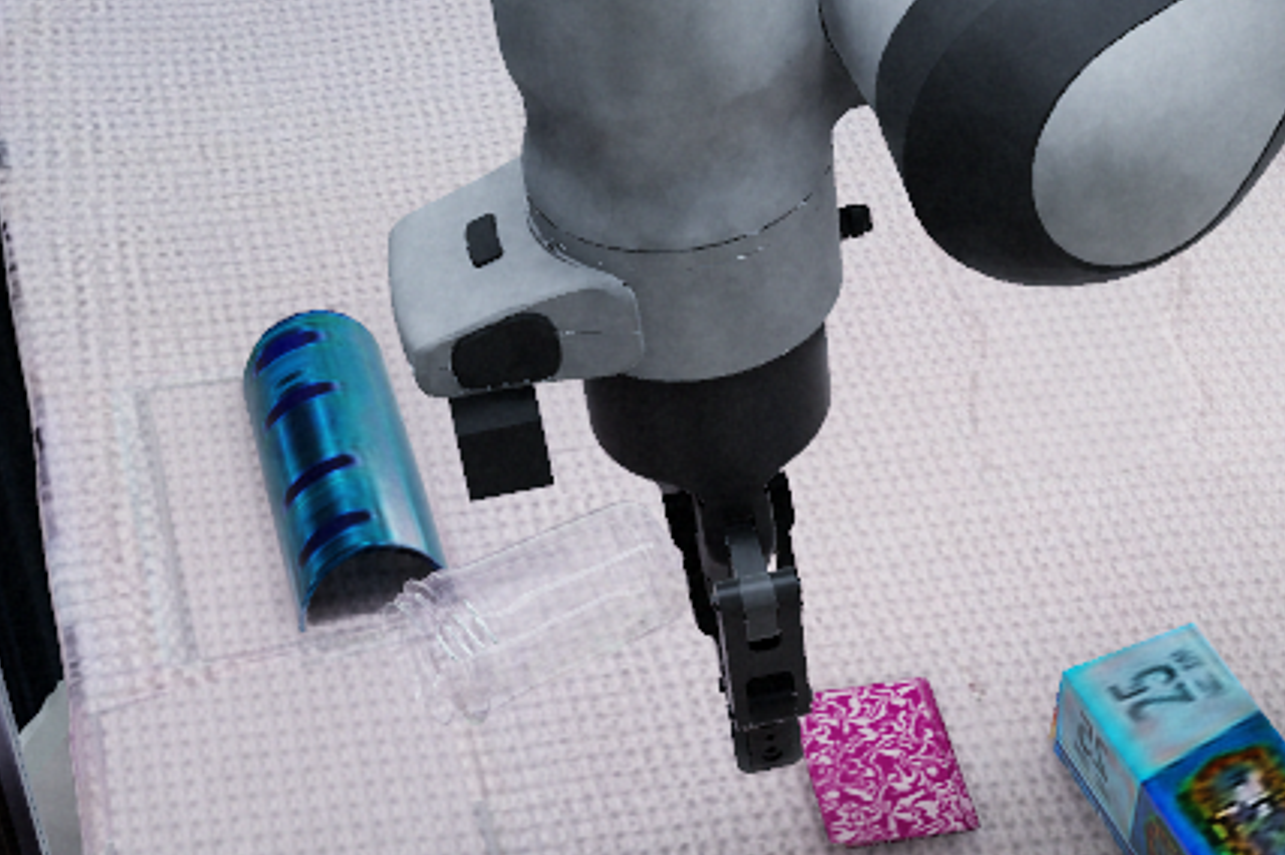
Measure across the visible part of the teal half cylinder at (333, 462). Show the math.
Actual size ≈ 6.7 cm
Edge pixels: (264, 482), (411, 440)
Apparent size = √((411 - 264)² + (482 - 440)²) = 153 px
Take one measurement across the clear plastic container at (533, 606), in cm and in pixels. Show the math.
Actual size ≈ 5.7 cm
Edge pixels: (504, 548), (567, 674)
Apparent size = √((567 - 504)² + (674 - 548)²) = 141 px
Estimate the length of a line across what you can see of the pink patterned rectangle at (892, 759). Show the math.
Actual size ≈ 5.6 cm
Edge pixels: (813, 782), (941, 746)
Apparent size = √((941 - 813)² + (782 - 746)²) = 133 px
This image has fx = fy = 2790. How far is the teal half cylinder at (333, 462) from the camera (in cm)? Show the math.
Distance from the camera = focal length · actual size / apparent size = 2790 · 6.7 / 153 = 122.2 cm
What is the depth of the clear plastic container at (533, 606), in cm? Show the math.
Distance from the camera = focal length · actual size / apparent size = 2790 · 5.7 / 141 = 112.8 cm
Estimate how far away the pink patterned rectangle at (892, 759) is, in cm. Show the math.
Distance from the camera = focal length · actual size / apparent size = 2790 · 5.6 / 133 = 117.5 cm
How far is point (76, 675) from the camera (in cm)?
116.1
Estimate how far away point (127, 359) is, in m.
1.308
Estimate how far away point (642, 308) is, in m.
0.774
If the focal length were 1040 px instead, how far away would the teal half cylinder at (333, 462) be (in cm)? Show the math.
Distance from the camera = focal length · actual size / apparent size = 1040 · 6.7 / 153 = 45.5 cm
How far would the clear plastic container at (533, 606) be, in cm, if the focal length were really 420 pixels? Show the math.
Distance from the camera = focal length · actual size / apparent size = 420 · 5.7 / 141 = 17.0 cm
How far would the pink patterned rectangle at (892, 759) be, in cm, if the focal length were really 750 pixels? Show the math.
Distance from the camera = focal length · actual size / apparent size = 750 · 5.6 / 133 = 31.6 cm
